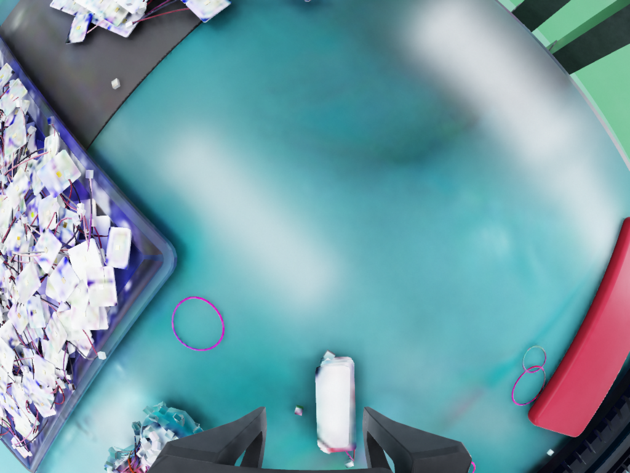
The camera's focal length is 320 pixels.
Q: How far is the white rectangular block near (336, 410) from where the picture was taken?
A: about 168 mm
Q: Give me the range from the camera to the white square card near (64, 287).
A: about 160 mm
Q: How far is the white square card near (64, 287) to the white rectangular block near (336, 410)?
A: about 183 mm
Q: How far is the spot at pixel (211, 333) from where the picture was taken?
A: about 177 mm
